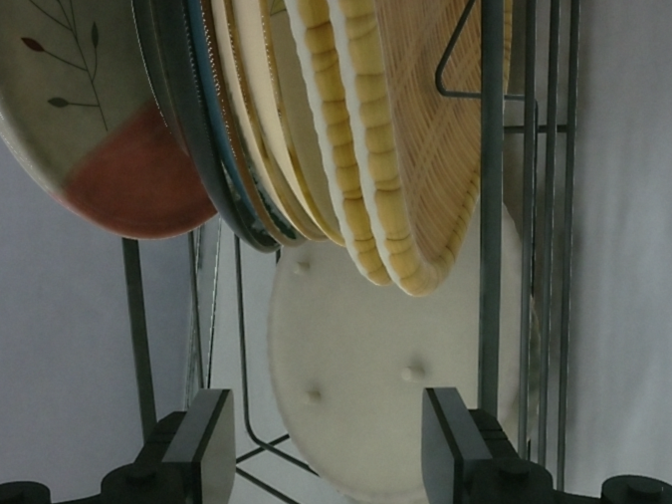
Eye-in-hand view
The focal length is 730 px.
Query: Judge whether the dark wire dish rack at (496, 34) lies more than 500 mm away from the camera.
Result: no
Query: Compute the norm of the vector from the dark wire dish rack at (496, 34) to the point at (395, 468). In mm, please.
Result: 202 mm
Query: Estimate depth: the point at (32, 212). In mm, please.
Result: 580 mm
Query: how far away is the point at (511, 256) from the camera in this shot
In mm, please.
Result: 312 mm
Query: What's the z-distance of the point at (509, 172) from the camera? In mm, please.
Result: 363 mm
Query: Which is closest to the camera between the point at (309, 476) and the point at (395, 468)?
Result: the point at (395, 468)
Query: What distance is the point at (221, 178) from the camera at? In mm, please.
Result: 263 mm
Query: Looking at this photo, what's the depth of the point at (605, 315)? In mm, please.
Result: 334 mm
